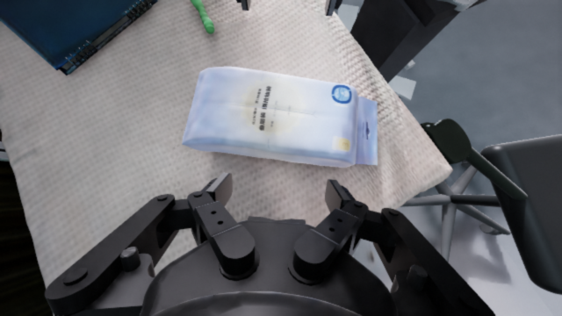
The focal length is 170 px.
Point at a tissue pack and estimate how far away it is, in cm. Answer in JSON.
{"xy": [228, 109], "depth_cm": 20.5}
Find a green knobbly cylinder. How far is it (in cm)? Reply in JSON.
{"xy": [211, 29], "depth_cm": 29.2}
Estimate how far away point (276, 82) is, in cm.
21.3
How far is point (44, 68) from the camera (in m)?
0.285
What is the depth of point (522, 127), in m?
1.083
